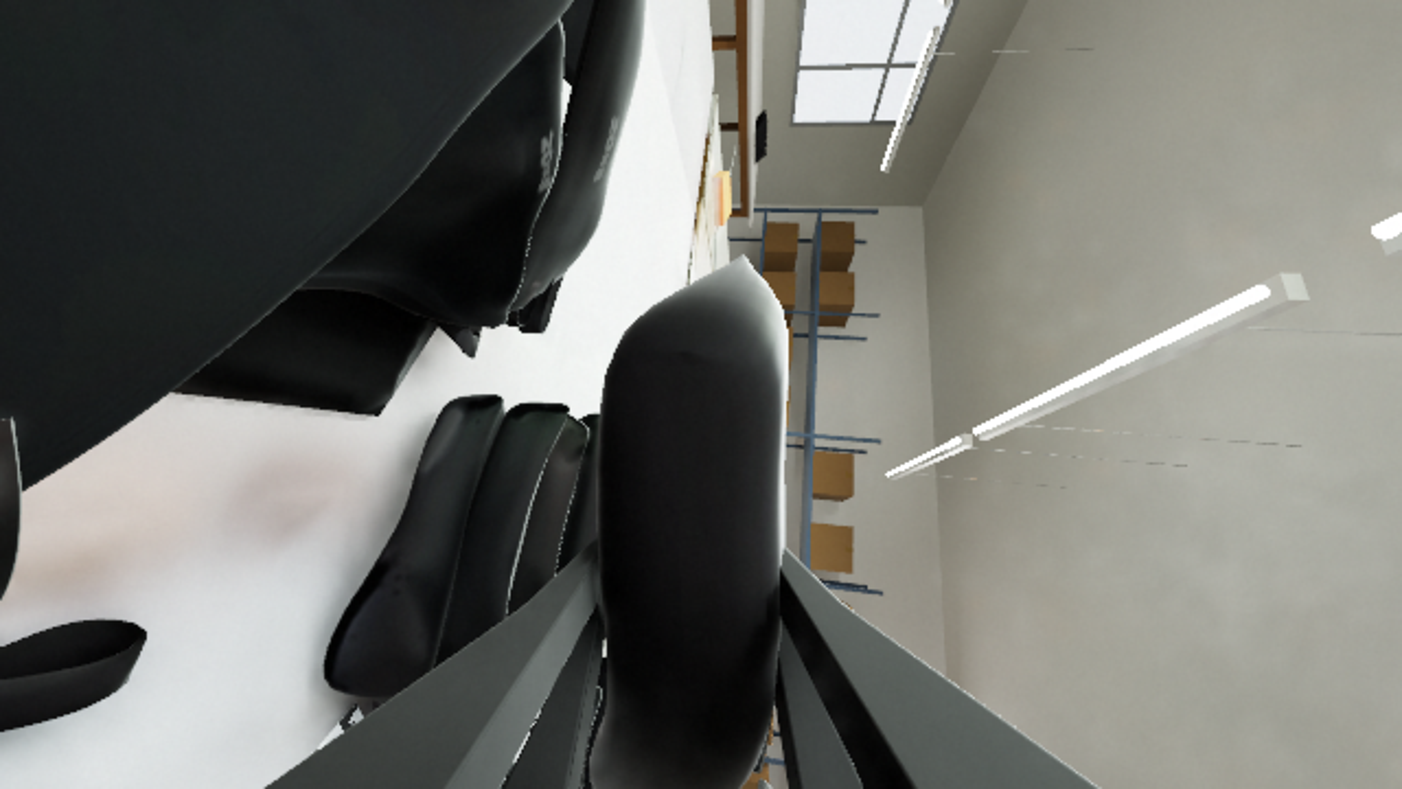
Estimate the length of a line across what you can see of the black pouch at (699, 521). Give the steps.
Actual size ≈ 3.7 cm
Edges: (596, 519), (783, 524)
Apparent size = √((783 − 596)² + (524 − 519)²) = 187 px
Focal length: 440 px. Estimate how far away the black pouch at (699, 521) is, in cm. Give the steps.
Distance = focal length × actual size / apparent size = 440 × 3.7 / 187 = 8.7 cm
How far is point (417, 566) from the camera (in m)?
0.219
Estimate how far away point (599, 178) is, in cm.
25.0
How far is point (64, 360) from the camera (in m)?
0.069
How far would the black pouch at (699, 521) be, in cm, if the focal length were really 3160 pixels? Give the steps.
Distance = focal length × actual size / apparent size = 3160 × 3.7 / 187 = 62.5 cm
